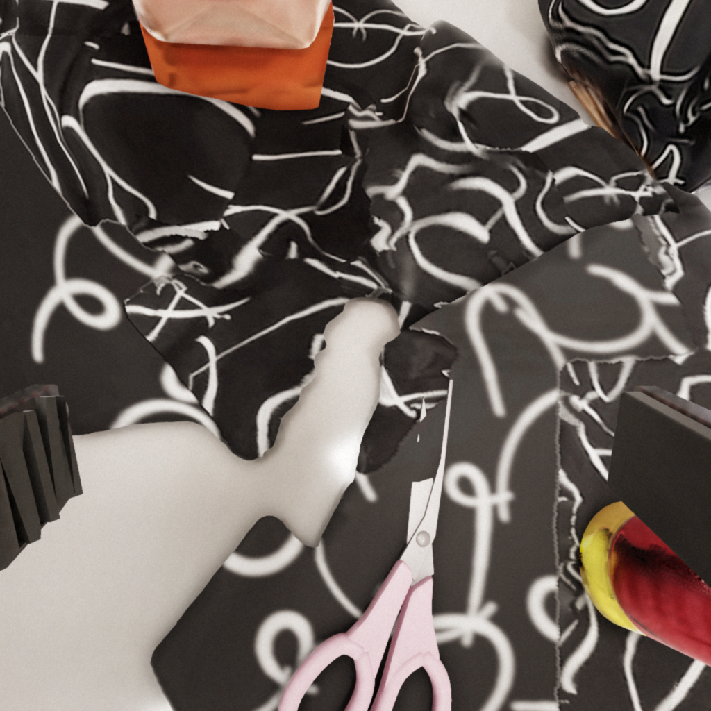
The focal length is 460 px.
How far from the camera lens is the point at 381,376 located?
0.225 meters

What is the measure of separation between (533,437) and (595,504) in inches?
1.84

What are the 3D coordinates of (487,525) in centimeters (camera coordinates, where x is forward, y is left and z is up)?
(22.0, -6.3, -8.0)

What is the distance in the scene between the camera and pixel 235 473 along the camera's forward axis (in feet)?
0.685

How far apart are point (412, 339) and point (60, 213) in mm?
154

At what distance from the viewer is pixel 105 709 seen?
182mm

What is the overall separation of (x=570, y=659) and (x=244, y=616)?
0.152 metres

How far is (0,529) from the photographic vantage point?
0.212 ft

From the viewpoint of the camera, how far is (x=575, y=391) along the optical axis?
0.803 ft

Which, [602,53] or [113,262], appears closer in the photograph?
[113,262]

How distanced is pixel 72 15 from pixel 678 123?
306 mm

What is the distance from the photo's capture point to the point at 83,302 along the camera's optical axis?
191 millimetres

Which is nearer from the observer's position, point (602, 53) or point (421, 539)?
point (421, 539)

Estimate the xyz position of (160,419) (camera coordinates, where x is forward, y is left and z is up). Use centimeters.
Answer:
(20.0, 8.4, -2.7)

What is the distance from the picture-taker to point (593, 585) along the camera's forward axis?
21.9 centimetres

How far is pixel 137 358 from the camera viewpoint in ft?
0.642

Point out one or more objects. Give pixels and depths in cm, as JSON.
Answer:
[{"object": "pink scissors", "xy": [417, 646], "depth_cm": 19.7}]

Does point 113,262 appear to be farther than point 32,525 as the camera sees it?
Yes
